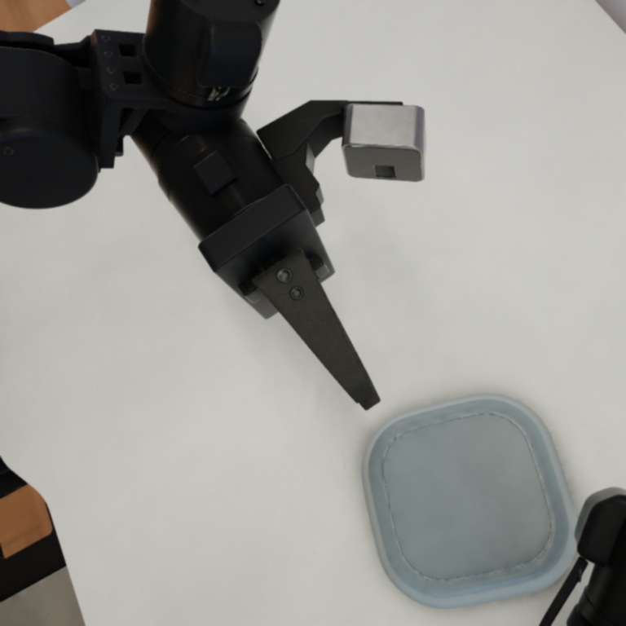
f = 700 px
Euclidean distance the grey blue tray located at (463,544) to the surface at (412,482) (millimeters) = 49
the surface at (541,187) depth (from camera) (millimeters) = 527
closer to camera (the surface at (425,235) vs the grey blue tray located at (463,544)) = grey blue tray located at (463,544)
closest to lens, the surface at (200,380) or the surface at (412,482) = surface at (412,482)
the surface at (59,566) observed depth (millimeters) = 628
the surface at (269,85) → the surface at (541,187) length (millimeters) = 250
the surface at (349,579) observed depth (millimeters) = 472
